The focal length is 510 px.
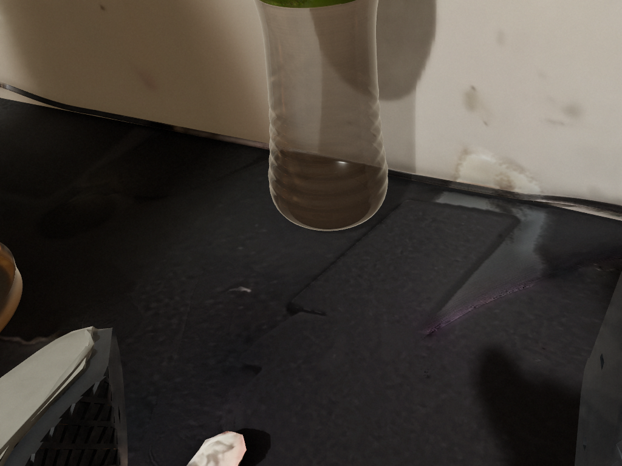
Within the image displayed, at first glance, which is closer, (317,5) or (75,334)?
(75,334)

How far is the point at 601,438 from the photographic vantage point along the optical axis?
0.064 m

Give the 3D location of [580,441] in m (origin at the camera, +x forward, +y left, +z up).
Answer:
(0.073, -0.039, -0.030)

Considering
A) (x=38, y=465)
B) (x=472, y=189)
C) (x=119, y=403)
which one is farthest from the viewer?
(x=472, y=189)

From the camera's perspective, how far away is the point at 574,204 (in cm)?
35.5

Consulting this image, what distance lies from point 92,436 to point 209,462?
0.202 m

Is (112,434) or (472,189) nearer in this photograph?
(112,434)

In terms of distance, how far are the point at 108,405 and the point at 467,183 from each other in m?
0.358

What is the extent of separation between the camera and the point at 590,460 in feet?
0.222

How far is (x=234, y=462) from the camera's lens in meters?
0.232

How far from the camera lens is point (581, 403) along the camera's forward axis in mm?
75

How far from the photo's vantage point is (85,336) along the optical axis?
0.063 meters

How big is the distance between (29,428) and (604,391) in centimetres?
6.6

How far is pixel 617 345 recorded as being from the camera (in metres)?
0.061

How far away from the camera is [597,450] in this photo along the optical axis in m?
0.065

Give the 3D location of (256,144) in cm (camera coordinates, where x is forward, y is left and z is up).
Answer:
(43.9, 4.7, 7.7)

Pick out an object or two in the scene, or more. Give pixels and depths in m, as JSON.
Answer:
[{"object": "clear bottle", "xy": [322, 192], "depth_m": 0.327}]

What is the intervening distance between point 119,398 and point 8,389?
0.057 feet
